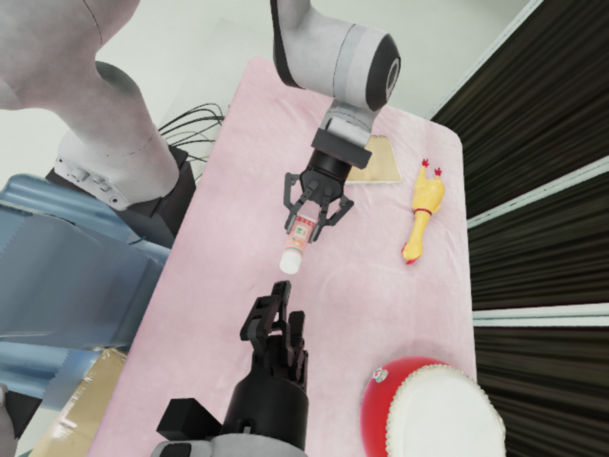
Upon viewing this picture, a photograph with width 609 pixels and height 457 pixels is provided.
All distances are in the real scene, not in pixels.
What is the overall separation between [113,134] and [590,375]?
122.5 centimetres

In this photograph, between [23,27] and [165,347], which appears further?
[165,347]

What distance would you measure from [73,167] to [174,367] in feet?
1.372

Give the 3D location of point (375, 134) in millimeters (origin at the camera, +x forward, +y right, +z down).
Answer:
(785, 207, -274)

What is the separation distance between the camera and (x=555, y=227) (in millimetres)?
1016

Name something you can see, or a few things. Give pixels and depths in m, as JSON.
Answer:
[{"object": "yellow rubber chicken", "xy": [425, 198], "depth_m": 0.691}, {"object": "toothpaste tube cap", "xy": [291, 260], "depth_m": 0.429}]

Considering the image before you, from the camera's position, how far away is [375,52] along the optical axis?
0.337 metres

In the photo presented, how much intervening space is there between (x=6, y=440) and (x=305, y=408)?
46.2 cm

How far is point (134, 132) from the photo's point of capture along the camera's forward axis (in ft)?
1.342

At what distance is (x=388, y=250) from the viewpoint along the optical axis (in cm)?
66.3

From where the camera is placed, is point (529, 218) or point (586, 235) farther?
point (529, 218)

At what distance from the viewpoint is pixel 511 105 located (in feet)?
3.016

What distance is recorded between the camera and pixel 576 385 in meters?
0.748

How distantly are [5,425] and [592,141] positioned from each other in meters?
1.608

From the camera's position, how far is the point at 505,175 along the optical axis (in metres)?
1.156

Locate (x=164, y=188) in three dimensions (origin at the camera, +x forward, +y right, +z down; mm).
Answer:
(555, -290, -81)

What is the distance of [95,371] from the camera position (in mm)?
671

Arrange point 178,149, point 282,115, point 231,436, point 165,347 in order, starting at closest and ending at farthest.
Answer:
point 231,436, point 165,347, point 178,149, point 282,115
